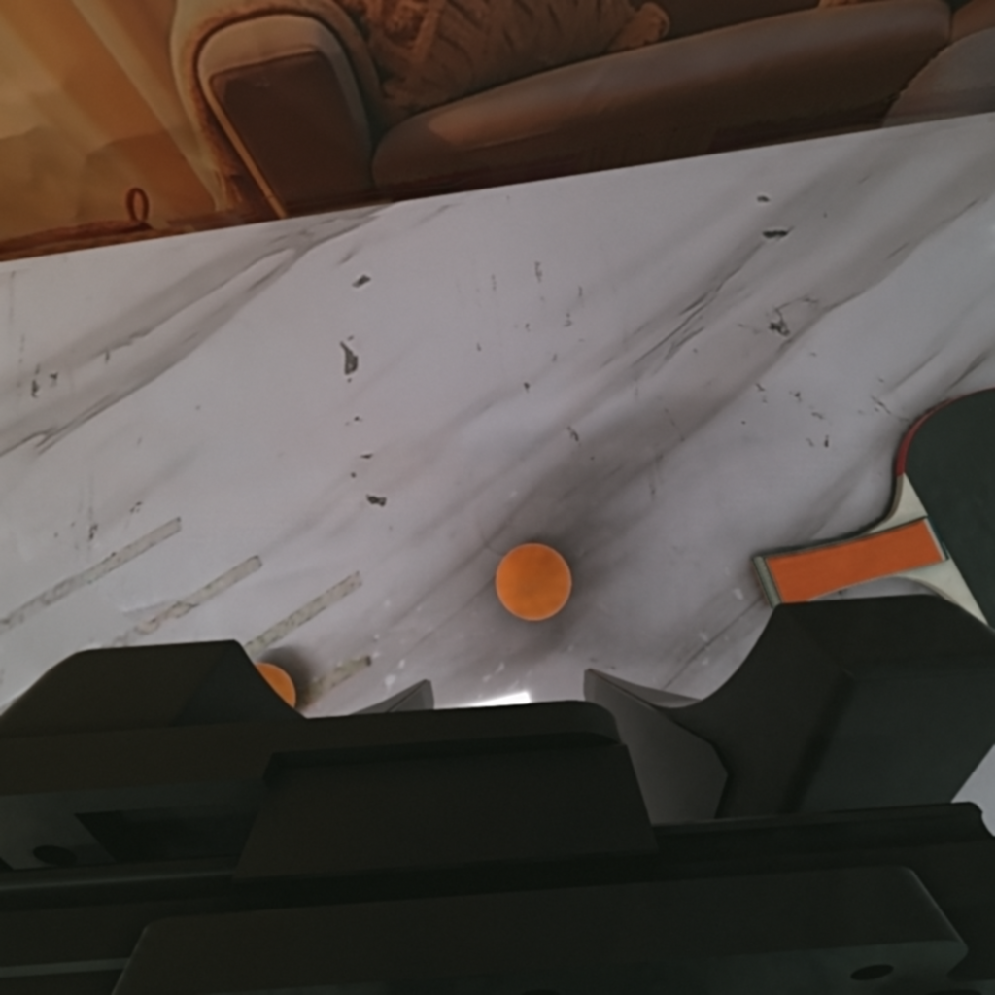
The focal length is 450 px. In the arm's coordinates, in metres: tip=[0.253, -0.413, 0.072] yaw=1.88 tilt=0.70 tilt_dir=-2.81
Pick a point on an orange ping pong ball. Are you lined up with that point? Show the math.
Orange ping pong ball: at (543, 583)
Spot straight below the gripper: (508, 648)
Gap right in the image ≈ 0.020 m
Gap up in the image ≈ 0.033 m
Image right, in the arm's axes = (cos(yaw), sin(yaw)) = (cos(1.88), sin(1.88)) = (-0.304, 0.953)
Image up, in the arm's axes = (-sin(yaw), cos(yaw)) = (-0.953, -0.304)
Move = gap right × image right + gap up × image up = 0.020 × (-0.304, 0.953) + 0.033 × (-0.953, -0.304) = (-0.038, 0.009) m
Target = tip + move = (0.253, -0.413) + (-0.038, 0.009) = (0.215, -0.404) m
Distance to move = √((-0.038)² + 0.009²) = 0.039 m
Lined up (within 0.02 m)? 0.039 ≥ 0.02, so no
